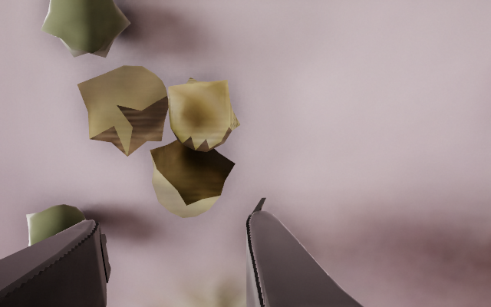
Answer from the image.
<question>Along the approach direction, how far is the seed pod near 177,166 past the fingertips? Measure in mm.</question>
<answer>6 millimeters.</answer>
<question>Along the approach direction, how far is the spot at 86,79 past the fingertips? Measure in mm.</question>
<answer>18 millimeters.</answer>
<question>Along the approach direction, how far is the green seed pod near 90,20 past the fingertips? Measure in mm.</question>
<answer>6 millimeters.</answer>
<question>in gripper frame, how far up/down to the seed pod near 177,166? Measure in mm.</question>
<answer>Up by 12 millimeters.</answer>
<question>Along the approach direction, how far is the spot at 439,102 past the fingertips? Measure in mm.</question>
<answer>18 millimeters.</answer>
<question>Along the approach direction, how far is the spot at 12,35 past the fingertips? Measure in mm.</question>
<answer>18 millimeters.</answer>
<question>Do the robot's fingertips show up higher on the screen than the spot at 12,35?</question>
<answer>No.</answer>
